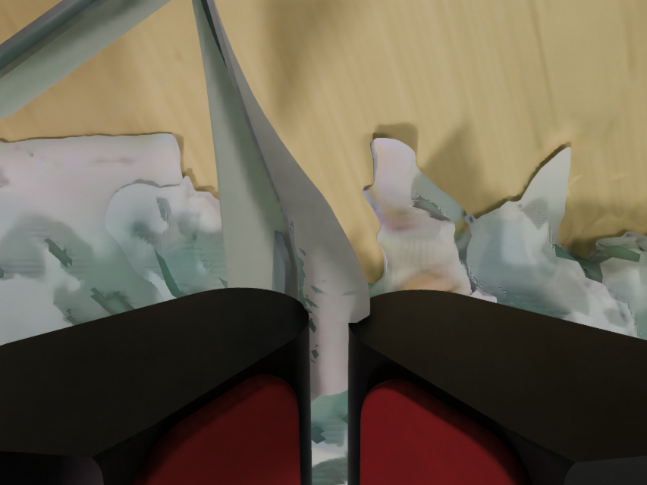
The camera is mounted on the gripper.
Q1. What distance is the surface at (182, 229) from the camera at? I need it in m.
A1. Depth: 0.272 metres.

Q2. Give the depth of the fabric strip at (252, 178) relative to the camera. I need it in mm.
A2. I'd estimate 140 millimetres.

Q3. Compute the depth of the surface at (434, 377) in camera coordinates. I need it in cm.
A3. I'd say 8.3 centimetres.

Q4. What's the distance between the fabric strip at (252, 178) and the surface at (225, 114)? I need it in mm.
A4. Looks like 18 millimetres.

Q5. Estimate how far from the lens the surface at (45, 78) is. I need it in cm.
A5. The camera is 15.7 centimetres from the surface at (45, 78).

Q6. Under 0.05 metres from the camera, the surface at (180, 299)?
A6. No.

